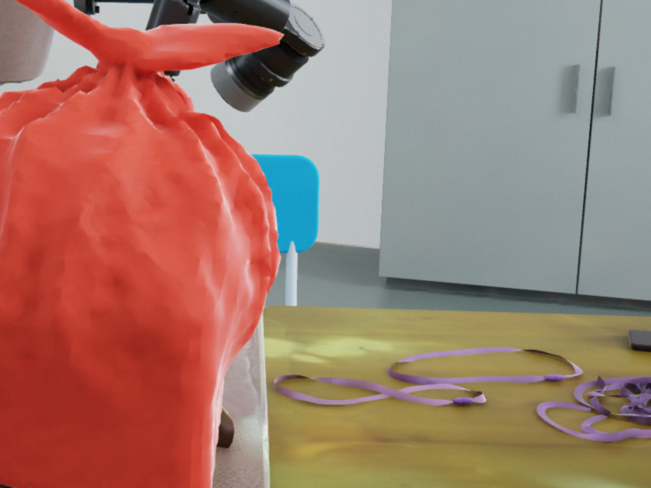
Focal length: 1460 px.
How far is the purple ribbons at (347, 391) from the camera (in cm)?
174.2
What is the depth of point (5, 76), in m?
2.004
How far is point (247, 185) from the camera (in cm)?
128.5
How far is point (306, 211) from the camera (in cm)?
279.8
